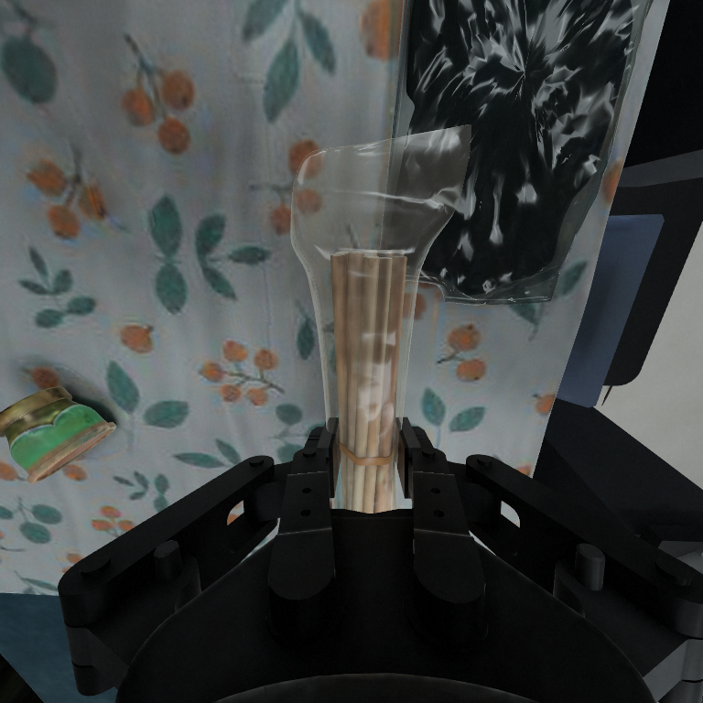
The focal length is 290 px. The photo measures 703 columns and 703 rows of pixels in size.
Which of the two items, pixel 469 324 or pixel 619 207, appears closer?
pixel 469 324

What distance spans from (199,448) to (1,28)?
0.987 ft

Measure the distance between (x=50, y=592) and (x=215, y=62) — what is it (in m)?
0.597

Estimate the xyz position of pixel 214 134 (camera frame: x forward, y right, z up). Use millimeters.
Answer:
(183, -85, 135)

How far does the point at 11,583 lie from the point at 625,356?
4.275 ft

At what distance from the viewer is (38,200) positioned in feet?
0.656

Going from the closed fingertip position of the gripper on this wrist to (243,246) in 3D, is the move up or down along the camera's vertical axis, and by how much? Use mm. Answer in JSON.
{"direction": "up", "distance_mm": 119}

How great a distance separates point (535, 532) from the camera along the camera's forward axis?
8.0 cm

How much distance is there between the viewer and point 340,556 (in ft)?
0.217

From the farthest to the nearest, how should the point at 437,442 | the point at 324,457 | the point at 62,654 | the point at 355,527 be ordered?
the point at 62,654
the point at 437,442
the point at 324,457
the point at 355,527

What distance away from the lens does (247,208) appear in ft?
0.651

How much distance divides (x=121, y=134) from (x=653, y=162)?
0.471 metres

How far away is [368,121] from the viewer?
0.179 m

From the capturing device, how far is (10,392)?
0.852ft

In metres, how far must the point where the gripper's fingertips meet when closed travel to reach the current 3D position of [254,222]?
0.162

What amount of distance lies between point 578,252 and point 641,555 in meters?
0.203

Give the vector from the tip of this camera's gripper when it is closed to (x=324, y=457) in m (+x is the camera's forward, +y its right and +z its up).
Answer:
(-0.040, -0.018, 0.006)

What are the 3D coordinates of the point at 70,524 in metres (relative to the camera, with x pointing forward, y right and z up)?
(0.323, -0.309, -0.189)

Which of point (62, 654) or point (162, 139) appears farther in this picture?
point (62, 654)

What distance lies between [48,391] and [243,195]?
21.7 cm

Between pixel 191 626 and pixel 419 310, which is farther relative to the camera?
pixel 419 310

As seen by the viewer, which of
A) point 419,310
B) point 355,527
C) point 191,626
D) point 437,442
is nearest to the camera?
point 191,626

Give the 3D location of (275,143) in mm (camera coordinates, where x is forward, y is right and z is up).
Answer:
(184, -47, 130)

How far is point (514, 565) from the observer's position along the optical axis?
0.087 metres

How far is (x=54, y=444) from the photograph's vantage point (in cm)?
21.8

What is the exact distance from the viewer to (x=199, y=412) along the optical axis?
0.263 metres

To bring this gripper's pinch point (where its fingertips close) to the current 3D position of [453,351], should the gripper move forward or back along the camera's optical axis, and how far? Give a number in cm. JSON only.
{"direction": "forward", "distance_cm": 8.5}
